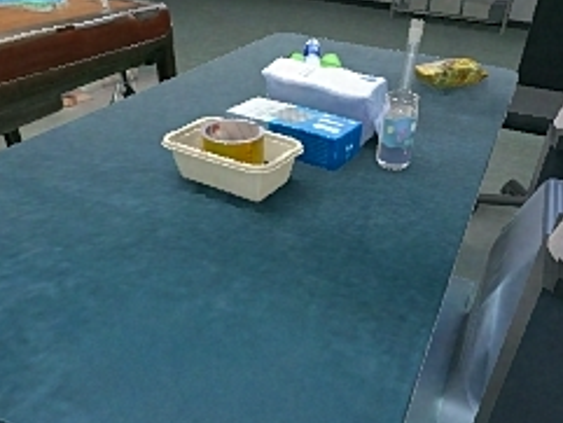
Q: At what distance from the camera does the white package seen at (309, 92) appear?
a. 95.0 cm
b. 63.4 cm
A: a.
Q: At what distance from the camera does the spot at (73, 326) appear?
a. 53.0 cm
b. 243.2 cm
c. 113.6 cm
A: a.
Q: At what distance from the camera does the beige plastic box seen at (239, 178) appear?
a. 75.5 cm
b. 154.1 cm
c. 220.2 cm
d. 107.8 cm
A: a.
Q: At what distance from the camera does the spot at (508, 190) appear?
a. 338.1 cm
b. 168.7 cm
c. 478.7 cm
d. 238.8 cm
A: d.
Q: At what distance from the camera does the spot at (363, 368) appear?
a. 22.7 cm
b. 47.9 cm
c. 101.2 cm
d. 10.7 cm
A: b.
